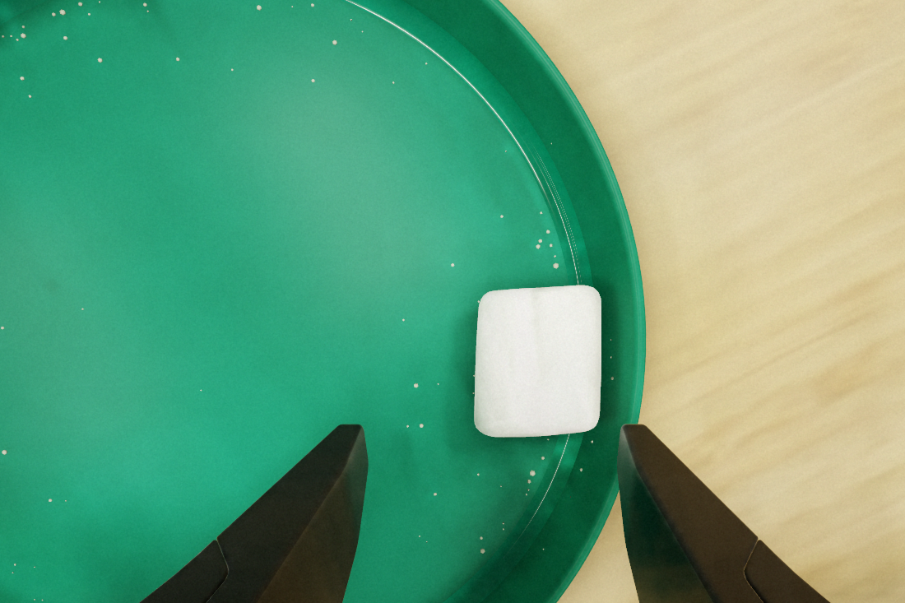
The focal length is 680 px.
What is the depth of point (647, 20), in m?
0.156
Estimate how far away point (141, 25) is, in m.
0.145
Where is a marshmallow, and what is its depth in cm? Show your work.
Location: (519, 379)
Endpoints: (537, 287), (537, 435)
Apparent size = 435 - 287 = 148 px
True size: about 2.9 cm
Depth = focal length * true size / apparent size = 680 * 2.9 / 148 = 13.3 cm
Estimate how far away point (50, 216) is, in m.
0.147
